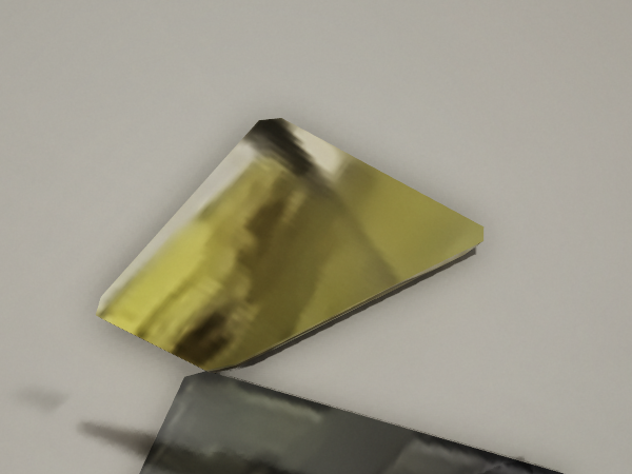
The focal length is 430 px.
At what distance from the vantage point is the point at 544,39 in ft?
0.407

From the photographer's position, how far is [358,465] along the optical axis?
2.94 inches

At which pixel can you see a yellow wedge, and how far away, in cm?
(221, 277), 7.7 cm

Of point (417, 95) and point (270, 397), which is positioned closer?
point (270, 397)

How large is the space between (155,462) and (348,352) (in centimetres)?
3.9

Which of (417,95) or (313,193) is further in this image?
(417,95)

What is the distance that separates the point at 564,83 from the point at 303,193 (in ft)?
0.277

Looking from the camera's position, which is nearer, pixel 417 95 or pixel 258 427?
pixel 258 427

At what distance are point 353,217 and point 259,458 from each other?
48 mm

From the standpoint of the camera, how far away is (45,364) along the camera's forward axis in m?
0.077

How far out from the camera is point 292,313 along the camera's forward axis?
0.077 meters

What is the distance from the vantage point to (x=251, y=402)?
0.076 metres

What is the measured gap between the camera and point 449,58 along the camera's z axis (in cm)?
11.6

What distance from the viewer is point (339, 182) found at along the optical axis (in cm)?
8.8

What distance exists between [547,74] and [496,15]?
0.022m

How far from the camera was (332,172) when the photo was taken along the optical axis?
0.088 metres

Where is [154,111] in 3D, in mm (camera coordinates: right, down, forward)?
(-35, -27, 99)

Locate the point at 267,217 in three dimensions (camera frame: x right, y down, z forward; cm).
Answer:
(-0.9, -0.3, 8.3)
